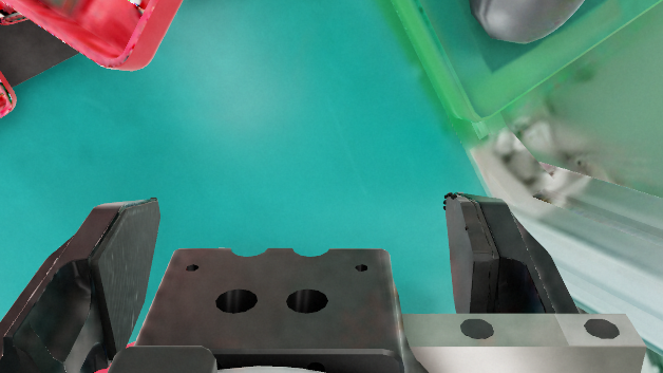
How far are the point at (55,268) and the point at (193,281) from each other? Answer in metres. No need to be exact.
0.05
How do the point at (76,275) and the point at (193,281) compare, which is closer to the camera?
point at (193,281)
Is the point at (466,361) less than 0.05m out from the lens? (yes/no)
no
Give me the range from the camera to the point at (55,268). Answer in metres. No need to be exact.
0.14
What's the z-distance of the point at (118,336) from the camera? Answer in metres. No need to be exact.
0.15
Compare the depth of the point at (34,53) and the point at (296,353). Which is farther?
point at (34,53)
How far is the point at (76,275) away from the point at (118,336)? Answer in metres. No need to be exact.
0.02
